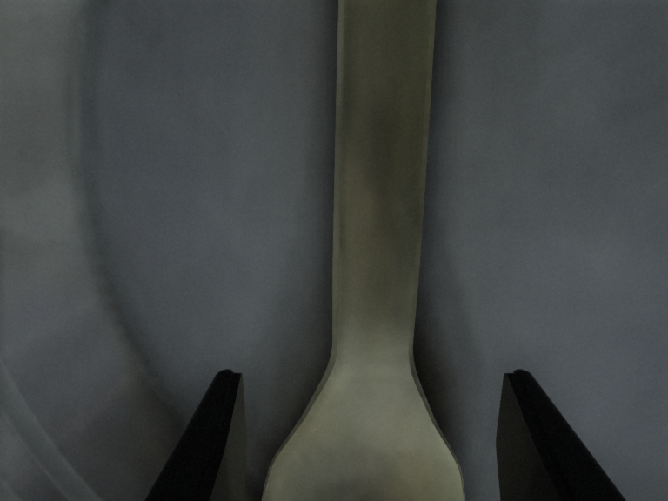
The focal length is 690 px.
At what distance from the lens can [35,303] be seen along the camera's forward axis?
0.329 ft

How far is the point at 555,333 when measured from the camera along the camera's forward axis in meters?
0.111

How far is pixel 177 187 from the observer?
10.1cm

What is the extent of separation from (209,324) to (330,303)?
0.066 feet

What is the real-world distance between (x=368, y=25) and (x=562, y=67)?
28 millimetres

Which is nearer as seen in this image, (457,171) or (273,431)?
(457,171)

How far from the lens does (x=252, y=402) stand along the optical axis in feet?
0.389

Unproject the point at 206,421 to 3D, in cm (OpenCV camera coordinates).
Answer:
(-1.4, 1.8, 7.3)

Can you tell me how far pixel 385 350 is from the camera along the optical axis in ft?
0.320

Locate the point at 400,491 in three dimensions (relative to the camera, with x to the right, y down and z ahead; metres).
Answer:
(0.012, 0.043, 0.123)

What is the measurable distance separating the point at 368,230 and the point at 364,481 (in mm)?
54

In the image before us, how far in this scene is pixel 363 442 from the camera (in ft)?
0.379

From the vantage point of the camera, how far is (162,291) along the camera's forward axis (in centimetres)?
10.9

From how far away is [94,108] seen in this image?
0.314 feet

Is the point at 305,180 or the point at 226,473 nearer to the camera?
the point at 226,473

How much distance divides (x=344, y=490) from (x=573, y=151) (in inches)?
2.78

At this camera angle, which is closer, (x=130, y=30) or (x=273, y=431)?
(x=130, y=30)
